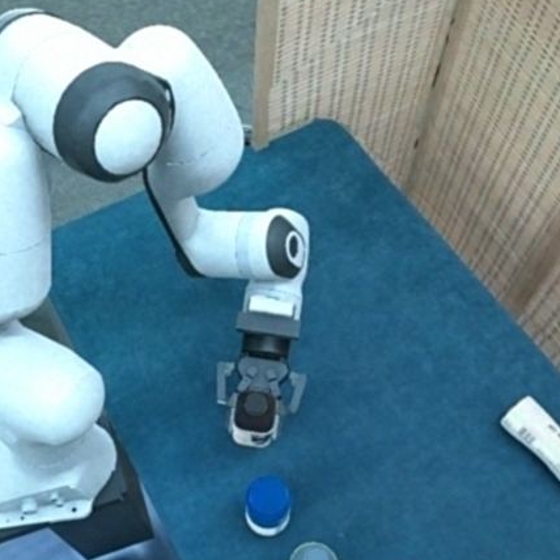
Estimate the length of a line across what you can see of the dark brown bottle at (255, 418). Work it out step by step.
Actual size ~ 5.7 cm
Opposite edges: (232, 415), (274, 421)
Apparent size = sqrt((274 - 232)**2 + (421 - 415)**2) = 42 px
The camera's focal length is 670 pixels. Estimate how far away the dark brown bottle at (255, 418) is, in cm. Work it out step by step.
Distance from the camera = focal length * actual size / apparent size = 670 * 5.7 / 42 = 90.9 cm
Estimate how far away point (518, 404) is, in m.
1.057
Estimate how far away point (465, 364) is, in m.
1.162
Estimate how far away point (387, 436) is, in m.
1.100
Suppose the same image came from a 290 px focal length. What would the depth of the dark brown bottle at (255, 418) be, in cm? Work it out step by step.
Distance from the camera = focal length * actual size / apparent size = 290 * 5.7 / 42 = 39.4 cm
